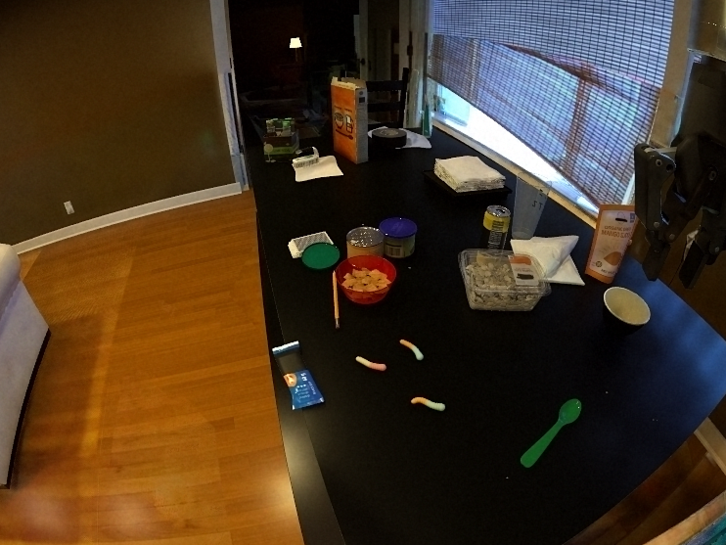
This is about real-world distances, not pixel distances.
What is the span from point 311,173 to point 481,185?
598mm

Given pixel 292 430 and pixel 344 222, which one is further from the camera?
pixel 344 222

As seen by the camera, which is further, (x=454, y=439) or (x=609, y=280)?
(x=609, y=280)

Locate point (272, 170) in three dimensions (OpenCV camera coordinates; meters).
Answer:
(-0.346, -0.388, 1.331)

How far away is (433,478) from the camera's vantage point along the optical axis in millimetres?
441

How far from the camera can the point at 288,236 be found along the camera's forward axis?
944mm

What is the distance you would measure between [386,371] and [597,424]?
0.374 m

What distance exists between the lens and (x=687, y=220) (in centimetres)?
19.1

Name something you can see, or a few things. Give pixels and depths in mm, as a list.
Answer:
- blue snack packet (297, 371): 581 mm
- orange cereal box (351, 103): 1234 mm
- dried mango bag (605, 255): 742 mm
- green spoon (570, 412): 502 mm
- translucent plastic cup (527, 192): 812 mm

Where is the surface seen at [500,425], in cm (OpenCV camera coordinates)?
(21.1, 23.5, 50.2)

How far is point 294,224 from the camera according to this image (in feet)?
3.256

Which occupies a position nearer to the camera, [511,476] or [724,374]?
[511,476]

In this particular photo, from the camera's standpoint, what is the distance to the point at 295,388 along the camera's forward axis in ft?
1.810

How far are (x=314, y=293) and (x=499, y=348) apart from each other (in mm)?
388

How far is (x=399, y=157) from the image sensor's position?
1.420m

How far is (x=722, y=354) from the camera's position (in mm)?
545

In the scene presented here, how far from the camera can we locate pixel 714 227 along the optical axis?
18.7 cm

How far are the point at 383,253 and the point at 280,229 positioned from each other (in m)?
0.310
